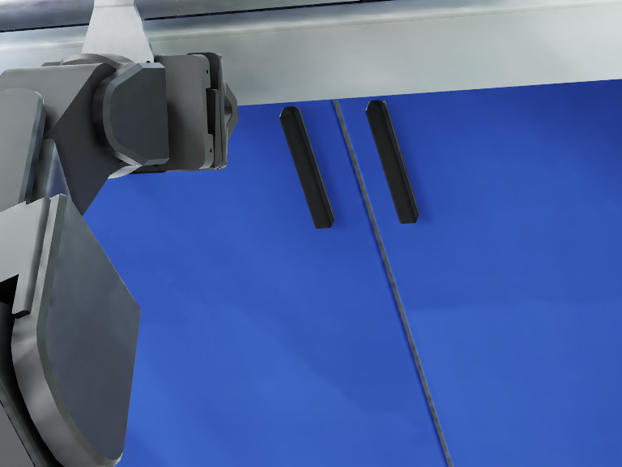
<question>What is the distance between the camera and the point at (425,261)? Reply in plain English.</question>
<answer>Looks like 2.38 m.</answer>
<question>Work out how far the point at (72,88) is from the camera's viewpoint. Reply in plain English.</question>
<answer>Somewhere near 1.80 m.</answer>
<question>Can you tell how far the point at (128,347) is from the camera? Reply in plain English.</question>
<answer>1.64 m, roughly.</answer>
